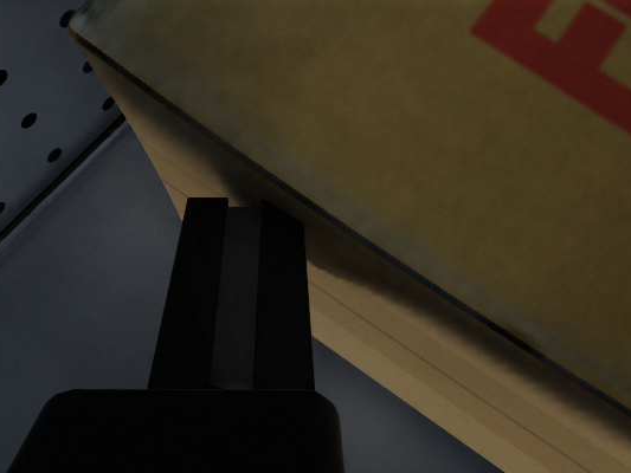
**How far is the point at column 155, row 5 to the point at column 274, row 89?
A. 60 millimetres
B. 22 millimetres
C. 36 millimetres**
B

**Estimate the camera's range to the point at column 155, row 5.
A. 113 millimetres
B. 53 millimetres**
A

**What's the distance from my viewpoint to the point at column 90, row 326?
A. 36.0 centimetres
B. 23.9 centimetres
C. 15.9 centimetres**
B

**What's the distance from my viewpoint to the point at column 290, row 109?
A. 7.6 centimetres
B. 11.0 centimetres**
B

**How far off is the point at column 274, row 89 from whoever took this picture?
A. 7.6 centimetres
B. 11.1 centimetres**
B

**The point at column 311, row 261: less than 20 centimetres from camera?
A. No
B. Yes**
B

